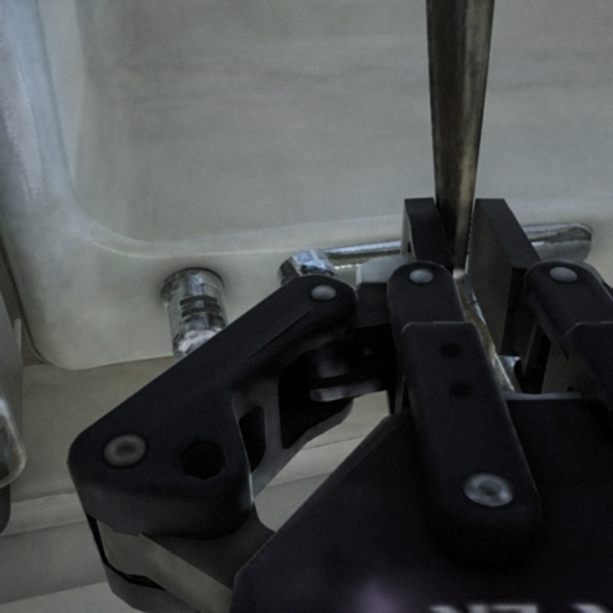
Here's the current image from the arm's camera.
Out of the point at x=543, y=497 and the point at x=53, y=132, which one is the farther away? the point at x=53, y=132
Out of the point at x=407, y=69 and the point at x=236, y=404, which one is the farther away? the point at x=407, y=69
Out of the point at x=322, y=524 and the point at x=514, y=6, which one is the farther away? the point at x=514, y=6
